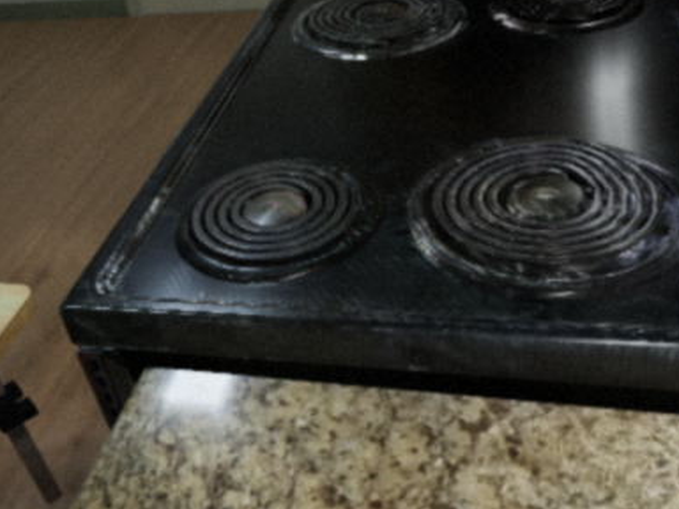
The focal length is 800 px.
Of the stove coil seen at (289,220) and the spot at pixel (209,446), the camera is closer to the spot at pixel (209,446).
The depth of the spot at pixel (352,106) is 868mm.
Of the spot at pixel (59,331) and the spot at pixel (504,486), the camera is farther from the spot at pixel (59,331).
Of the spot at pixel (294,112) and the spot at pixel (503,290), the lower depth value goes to the spot at pixel (503,290).
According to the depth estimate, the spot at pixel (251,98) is 913mm from the camera.
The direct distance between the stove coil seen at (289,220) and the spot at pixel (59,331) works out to 1508mm.
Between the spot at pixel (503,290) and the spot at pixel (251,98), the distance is 435mm.
